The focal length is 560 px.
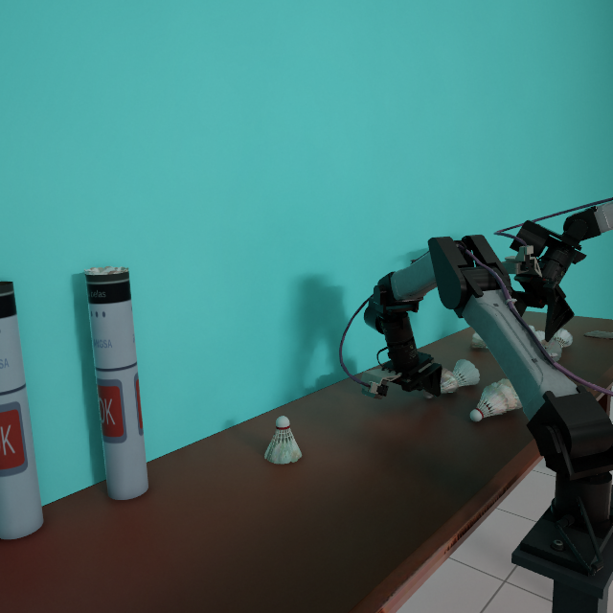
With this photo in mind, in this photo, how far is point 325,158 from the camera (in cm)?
121.9

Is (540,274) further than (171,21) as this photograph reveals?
Yes

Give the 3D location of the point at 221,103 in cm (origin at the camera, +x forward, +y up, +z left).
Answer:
(99.2, 36.2, 15.1)

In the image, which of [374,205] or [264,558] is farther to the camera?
[374,205]

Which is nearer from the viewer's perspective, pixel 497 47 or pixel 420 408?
pixel 420 408

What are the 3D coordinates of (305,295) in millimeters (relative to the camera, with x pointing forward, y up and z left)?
(1212, 24, 3)

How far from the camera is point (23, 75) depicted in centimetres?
74.0

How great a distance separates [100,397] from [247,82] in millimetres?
623

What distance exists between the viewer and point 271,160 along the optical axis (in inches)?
43.22

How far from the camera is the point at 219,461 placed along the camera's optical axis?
941mm

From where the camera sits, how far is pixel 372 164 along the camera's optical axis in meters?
1.353

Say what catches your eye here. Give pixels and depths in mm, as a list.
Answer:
- white shuttlecock tube (114, 414): 800 mm
- white feather shuttlecock (468, 370): 1244 mm

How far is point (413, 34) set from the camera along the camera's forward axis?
1434 mm

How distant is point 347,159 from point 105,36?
604mm

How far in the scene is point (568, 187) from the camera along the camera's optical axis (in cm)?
249.5

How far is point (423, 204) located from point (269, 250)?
0.620 meters

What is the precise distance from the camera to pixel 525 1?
1.945 meters

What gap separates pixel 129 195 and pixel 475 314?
562 mm
